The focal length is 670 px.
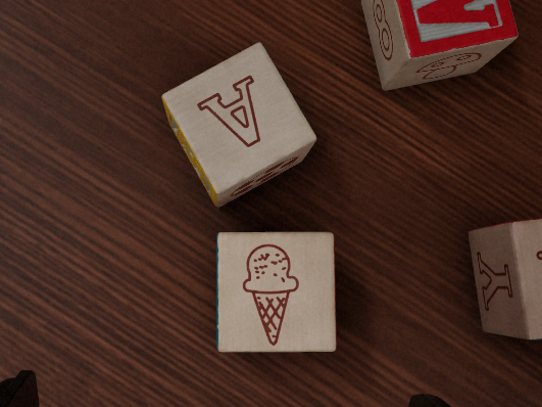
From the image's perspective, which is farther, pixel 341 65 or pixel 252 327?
pixel 341 65

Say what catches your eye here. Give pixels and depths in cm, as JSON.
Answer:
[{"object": "white block", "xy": [297, 285], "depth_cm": 16.9}]

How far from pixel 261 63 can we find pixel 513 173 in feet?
0.289

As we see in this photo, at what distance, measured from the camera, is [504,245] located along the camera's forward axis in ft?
0.584

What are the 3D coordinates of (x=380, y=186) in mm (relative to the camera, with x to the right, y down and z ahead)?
(33, -5, 205)

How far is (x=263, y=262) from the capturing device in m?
0.169

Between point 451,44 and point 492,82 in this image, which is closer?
point 451,44

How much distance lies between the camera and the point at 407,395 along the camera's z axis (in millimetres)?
198

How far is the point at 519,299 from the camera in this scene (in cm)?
17.3

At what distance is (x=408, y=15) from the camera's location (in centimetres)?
17.9

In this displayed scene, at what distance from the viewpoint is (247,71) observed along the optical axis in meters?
0.172

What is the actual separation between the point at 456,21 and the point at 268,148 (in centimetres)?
6.1

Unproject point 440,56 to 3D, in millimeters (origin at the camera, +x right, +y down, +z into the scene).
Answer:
(45, -39, 182)

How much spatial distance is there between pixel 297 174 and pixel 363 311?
4.5 centimetres

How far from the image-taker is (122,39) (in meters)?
0.204

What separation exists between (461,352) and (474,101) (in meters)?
0.076

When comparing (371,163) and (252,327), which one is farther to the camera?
(371,163)

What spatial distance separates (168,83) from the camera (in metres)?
0.203
